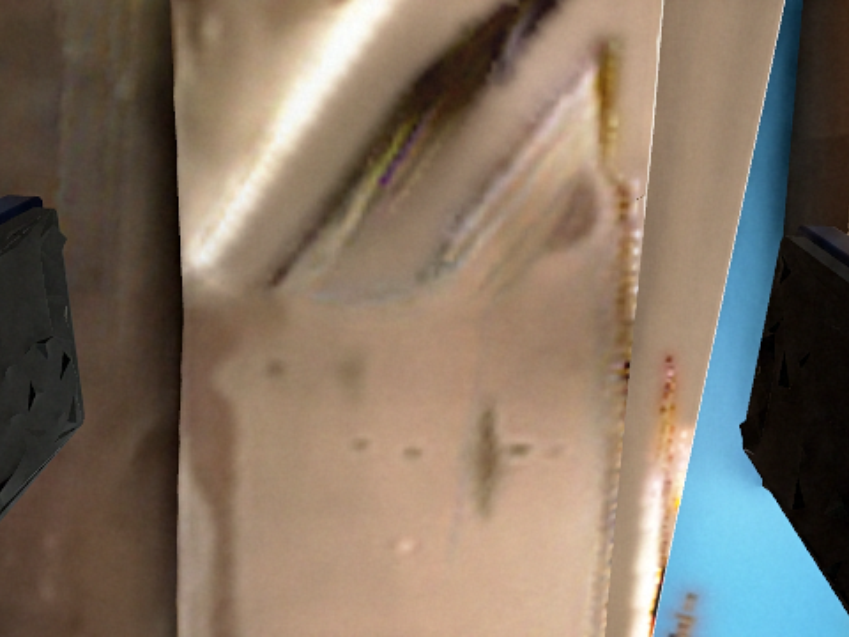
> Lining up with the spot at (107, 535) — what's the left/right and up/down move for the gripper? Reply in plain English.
4.7 cm left and 4.1 cm down to line up with the spot at (107, 535).
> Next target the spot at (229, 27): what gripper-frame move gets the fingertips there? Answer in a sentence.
Move the gripper 2.1 cm left, 3.1 cm up and 1.2 cm forward.
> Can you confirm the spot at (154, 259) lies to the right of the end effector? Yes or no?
no
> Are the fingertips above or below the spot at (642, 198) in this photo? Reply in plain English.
The fingertips appear below the spot at (642, 198) in the photo.
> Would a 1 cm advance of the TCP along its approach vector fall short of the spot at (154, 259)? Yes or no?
yes
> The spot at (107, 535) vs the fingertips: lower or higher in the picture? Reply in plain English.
In the picture, the spot at (107, 535) appears lower than the fingertips.
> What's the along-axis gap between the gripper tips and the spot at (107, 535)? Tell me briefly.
1.9 cm in the pointing direction.
